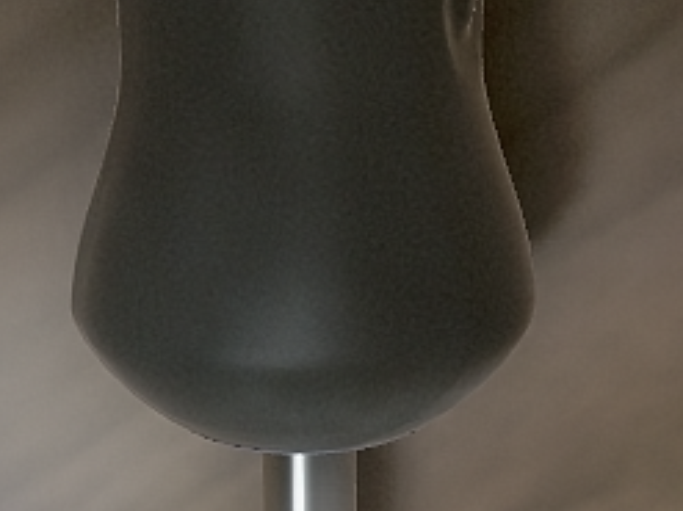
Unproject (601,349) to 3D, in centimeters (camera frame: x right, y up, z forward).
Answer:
(1.9, -0.7, 12.3)

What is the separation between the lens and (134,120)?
99 mm

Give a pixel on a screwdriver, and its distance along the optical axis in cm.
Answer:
(300, 208), 9.4 cm

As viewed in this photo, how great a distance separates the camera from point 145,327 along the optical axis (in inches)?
3.83

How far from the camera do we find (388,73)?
0.094 m

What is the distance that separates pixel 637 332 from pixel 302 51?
0.041m

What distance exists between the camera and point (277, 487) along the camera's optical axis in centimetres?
10.9

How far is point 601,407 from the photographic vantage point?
4.87 inches

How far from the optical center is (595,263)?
4.78 inches

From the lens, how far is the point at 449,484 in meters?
0.125

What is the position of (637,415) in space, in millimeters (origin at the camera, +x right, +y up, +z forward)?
(22, -12, 124)

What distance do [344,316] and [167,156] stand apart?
14 millimetres

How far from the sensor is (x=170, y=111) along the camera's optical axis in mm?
96
